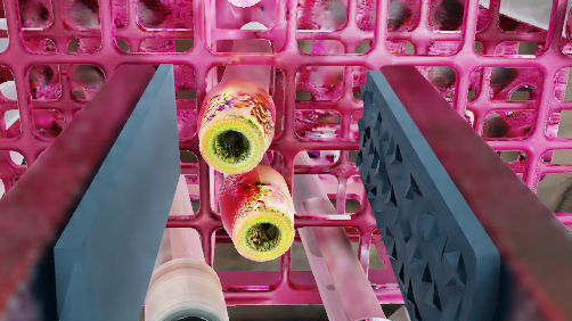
<question>What is the direct line distance between point (225, 50) and point (533, 173)?
(A) 156 millimeters
(B) 103 millimeters</question>
<answer>(B)</answer>
<question>I need to know: is point (533, 173) nearer the camera than point (225, 50) is?
(A) No
(B) Yes</question>
<answer>(B)</answer>
<question>Compared with point (386, 68), is point (132, 233) closer to the camera?
(A) No
(B) Yes</question>
<answer>(B)</answer>
<question>So how far away from us is point (416, 314) in this picture?
(A) 609 millimeters
(B) 59 millimeters
(C) 280 millimeters
(D) 129 millimeters</question>
<answer>(B)</answer>
<question>Distance from point (556, 250) to point (132, 233)?
(A) 24 millimeters
(B) 132 millimeters
(C) 74 millimeters
(D) 42 millimeters</question>
<answer>(D)</answer>
<question>Distance of point (556, 250) from camera < 20 millimeters?
(A) Yes
(B) No</question>
<answer>(B)</answer>
<question>What is the distance between the camera and point (82, 148)?
(A) 60 millimeters
(B) 32 millimeters</question>
<answer>(A)</answer>
